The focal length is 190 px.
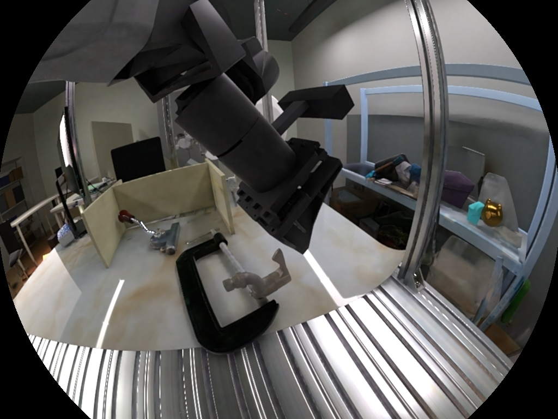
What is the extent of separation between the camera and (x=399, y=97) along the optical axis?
51.18 inches

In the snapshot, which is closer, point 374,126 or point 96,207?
point 96,207

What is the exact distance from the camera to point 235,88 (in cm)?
12.7

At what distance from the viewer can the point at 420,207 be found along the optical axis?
0.25 meters

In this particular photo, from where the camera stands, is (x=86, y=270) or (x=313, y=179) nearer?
(x=313, y=179)

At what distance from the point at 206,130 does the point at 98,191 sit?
6.077 ft

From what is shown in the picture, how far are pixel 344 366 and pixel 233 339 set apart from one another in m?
0.16

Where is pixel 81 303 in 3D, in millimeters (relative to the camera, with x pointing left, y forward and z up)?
(462, 243, -220)

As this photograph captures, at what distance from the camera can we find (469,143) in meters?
0.79

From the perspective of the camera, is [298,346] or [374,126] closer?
[298,346]

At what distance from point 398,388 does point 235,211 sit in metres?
0.64

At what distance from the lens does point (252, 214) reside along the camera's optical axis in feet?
0.61

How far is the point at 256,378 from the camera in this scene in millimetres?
184

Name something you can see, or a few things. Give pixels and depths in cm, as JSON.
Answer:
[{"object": "blue tissue pack", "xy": [66, 238], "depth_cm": 44.3}]

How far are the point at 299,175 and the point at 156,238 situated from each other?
0.48 m

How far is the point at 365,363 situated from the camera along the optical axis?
18.6cm

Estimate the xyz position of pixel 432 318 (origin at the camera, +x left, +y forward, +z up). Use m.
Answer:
(-0.259, 0.217, -0.184)

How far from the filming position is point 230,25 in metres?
0.09
